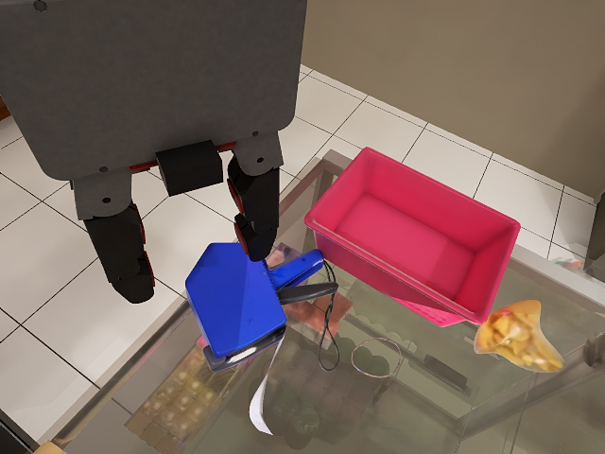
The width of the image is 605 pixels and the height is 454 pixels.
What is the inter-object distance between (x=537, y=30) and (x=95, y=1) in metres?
2.102

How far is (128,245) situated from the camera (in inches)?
13.47

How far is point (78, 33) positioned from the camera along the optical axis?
20.4cm

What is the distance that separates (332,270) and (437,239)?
187 millimetres

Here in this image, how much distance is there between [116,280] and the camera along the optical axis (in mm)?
371

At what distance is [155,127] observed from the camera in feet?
0.871

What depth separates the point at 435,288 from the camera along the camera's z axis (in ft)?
1.925

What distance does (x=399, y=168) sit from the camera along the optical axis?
631 millimetres

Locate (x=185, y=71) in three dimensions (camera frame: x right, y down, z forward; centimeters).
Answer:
(-7.1, -9.4, 24.6)

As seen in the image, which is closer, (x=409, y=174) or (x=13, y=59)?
(x=13, y=59)

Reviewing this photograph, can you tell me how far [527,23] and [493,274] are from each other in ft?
5.781

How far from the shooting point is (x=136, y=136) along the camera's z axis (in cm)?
26.4

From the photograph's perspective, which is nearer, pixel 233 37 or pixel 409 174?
pixel 233 37

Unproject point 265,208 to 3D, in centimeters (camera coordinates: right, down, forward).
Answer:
(-3.6, -1.8, 39.2)

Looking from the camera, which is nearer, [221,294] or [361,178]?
[221,294]

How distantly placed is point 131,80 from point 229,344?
31.6 centimetres

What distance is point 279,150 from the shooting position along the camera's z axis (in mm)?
340
